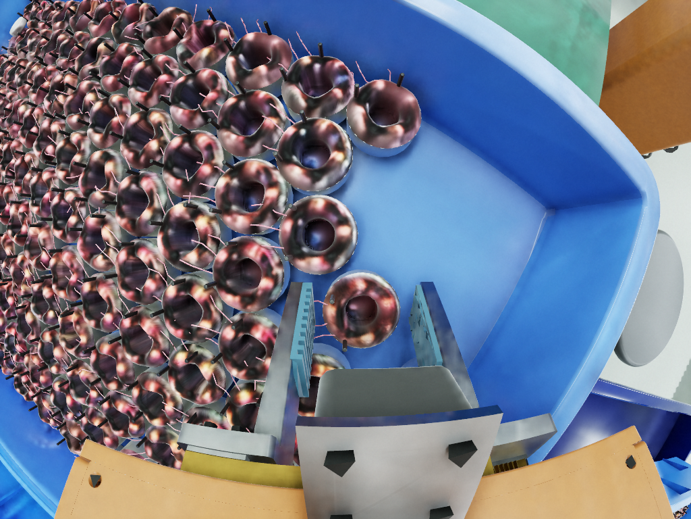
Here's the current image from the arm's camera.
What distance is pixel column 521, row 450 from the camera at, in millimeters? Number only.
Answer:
66
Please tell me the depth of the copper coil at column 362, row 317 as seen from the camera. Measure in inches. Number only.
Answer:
6.0
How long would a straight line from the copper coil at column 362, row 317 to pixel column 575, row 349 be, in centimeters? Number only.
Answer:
10.2
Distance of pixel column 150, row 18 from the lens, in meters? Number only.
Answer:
0.127
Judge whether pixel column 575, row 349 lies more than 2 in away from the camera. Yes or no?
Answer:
yes
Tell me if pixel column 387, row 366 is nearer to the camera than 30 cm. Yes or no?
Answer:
yes
